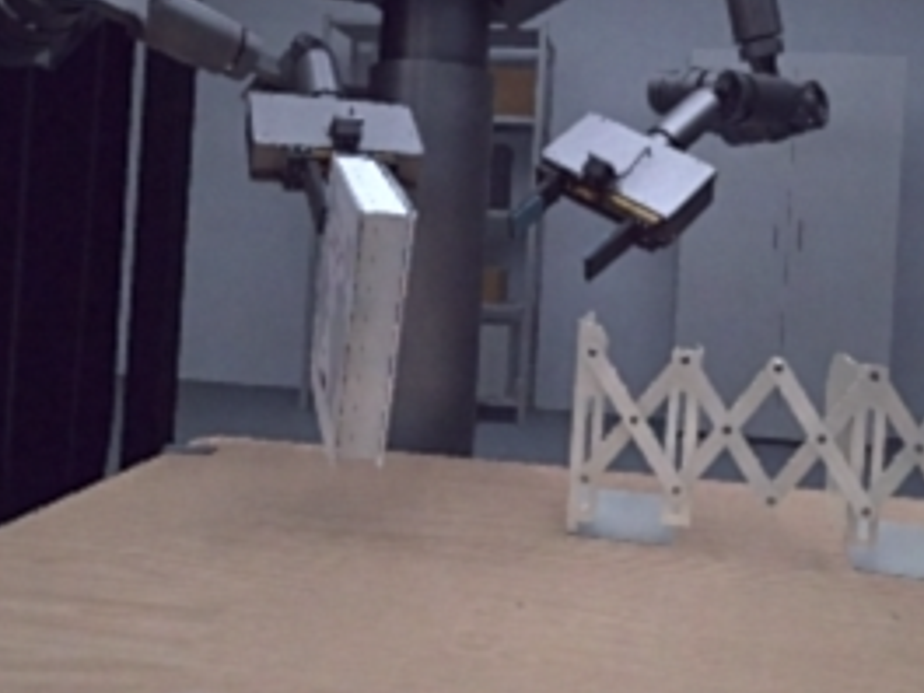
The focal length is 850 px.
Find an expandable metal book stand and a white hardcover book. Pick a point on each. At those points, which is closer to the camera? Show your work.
Expandable metal book stand: at (652, 512), depth ≈ 74.5 cm
White hardcover book: at (372, 246), depth ≈ 60.3 cm
Depths: 60.3 < 74.5
Closer to the camera: white hardcover book
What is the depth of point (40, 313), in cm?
204.6
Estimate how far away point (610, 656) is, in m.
0.486
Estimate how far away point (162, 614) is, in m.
0.505
